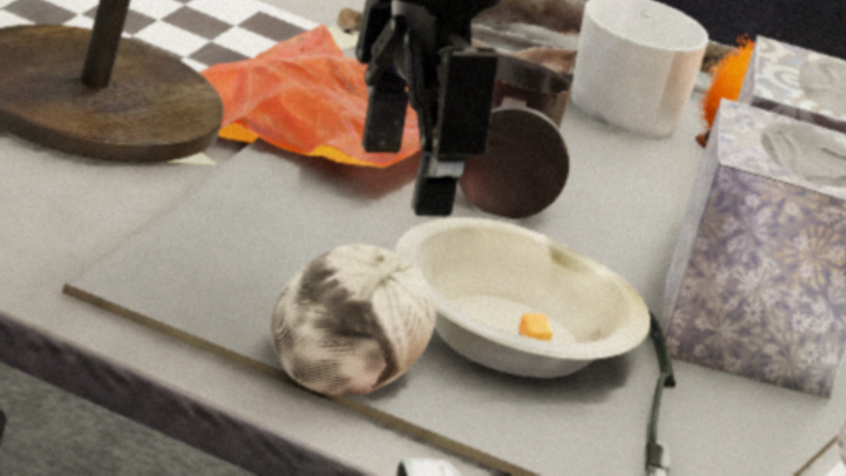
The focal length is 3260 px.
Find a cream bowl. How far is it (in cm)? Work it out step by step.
Pixel: (594, 320)
Opposite edges: (396, 242), (620, 354)
Size in pixels = sqrt((620 - 396)^2 + (354 - 242)^2) = 250 px
Actual size: about 15.1 cm
Depth = focal length * actual size / size in pixels = 3260 * 15.1 / 250 = 196.9 cm
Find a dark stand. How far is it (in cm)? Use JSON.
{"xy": [108, 106], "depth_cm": 205.7}
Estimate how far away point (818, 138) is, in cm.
201.5
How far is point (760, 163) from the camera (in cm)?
194.7
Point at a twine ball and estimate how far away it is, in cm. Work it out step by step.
Pixel: (370, 332)
Opposite edges: (293, 379), (411, 262)
Size in pixels = sqrt((411 - 293)^2 + (379 - 262)^2) = 166 px
Actual size: about 9.3 cm
Depth = focal length * actual size / size in pixels = 3260 * 9.3 / 166 = 182.6 cm
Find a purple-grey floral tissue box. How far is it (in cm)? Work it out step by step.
Pixel: (747, 315)
Opposite edges: (740, 376), (816, 126)
Size in pixels = sqrt((816 - 740)^2 + (376 - 126)^2) = 261 px
Actual size: about 16.5 cm
Depth = focal length * actual size / size in pixels = 3260 * 16.5 / 261 = 206.1 cm
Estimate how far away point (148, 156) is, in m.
2.027
